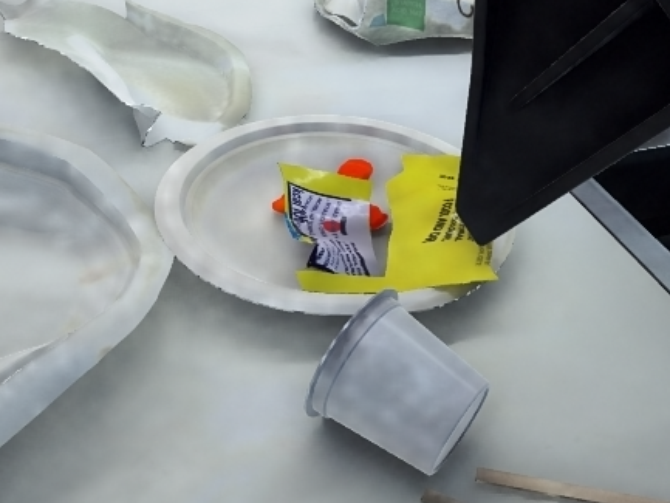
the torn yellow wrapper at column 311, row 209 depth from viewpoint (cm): 37.8
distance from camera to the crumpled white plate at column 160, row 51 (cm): 52.0
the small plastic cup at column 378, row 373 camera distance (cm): 27.1
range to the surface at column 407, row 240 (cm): 35.8
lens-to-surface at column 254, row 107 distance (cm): 47.6
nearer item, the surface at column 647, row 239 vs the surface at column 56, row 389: surface at column 56, row 389
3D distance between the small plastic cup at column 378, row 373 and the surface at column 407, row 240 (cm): 9.7
